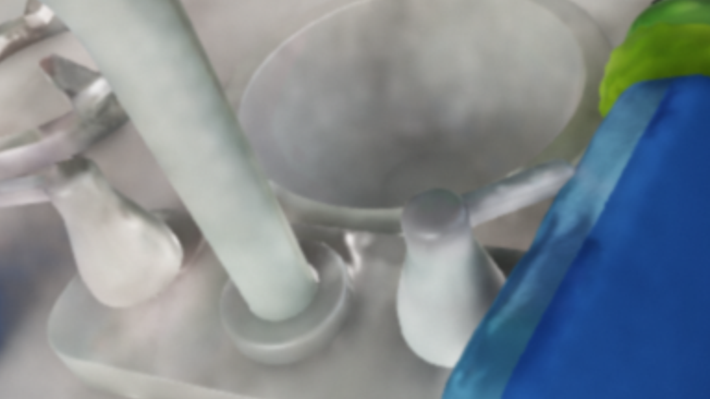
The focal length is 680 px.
how far away is the point at column 104, row 274 from the camera in this shot
No need to be exact. -> Around 8in
how far away is the point at column 429, row 372 from the camera in this shot
No need to be exact. -> Around 7in
Roughly how far is the point at column 429, row 372 from the point at column 341, row 185 in the actual scene? No need to be exact. -> Around 6in
I need to know which is nearer the camera, the point at column 566, row 111 or the point at column 546, row 176. -> The point at column 546, row 176
Say the depth of the point at column 159, row 344. No need to be exact. -> Around 8in
Tell me the distance between the point at column 159, row 344 and the point at column 546, row 176. No need to be exact. -> Around 5in
